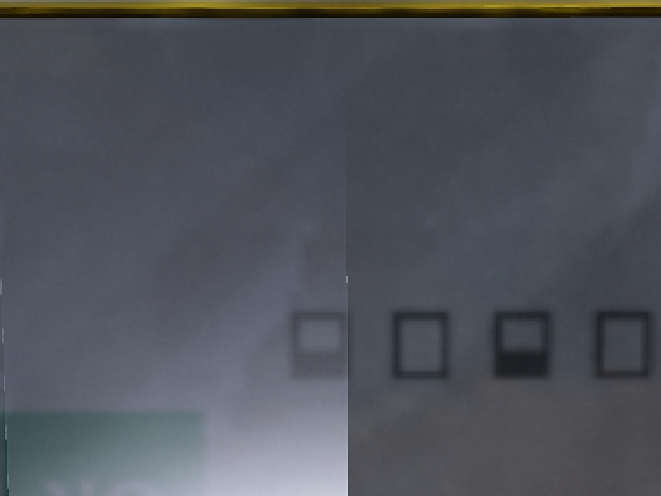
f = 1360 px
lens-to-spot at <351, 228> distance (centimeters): 12
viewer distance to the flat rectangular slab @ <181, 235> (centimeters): 12
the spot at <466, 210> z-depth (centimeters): 12
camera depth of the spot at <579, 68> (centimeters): 12
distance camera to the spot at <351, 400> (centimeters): 12
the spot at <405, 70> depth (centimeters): 12
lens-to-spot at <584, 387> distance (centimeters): 12
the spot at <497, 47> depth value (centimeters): 12
